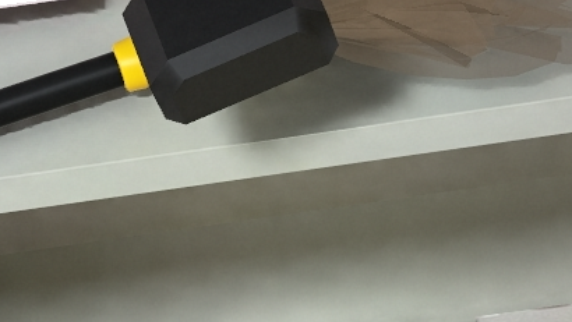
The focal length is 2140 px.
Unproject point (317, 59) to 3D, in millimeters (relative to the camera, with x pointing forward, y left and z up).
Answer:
(694, -10, 33)

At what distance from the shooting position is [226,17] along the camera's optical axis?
26.89 inches

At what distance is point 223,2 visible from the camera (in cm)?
68.7

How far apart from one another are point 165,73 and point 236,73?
0.075ft

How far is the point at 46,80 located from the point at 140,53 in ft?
0.374

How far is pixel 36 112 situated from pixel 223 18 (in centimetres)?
14.1

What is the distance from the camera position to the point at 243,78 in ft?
2.262

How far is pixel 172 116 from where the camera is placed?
27.46 inches

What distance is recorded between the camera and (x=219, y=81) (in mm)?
687

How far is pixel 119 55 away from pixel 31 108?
1.51 inches

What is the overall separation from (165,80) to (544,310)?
359mm

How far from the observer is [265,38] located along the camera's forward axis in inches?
26.77

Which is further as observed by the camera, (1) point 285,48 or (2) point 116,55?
(2) point 116,55

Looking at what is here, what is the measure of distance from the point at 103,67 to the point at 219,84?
12.2cm

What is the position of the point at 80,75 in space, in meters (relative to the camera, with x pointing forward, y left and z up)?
(0.799, 0.077, 0.032)

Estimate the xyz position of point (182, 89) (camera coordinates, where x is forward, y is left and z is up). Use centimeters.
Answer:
(68.4, 3.3, 2.3)

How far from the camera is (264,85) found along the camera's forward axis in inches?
27.39

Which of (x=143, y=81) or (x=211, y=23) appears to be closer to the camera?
(x=211, y=23)

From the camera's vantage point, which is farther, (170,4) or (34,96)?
(34,96)

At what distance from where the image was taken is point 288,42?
68.3 cm

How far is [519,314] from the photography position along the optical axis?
991 millimetres
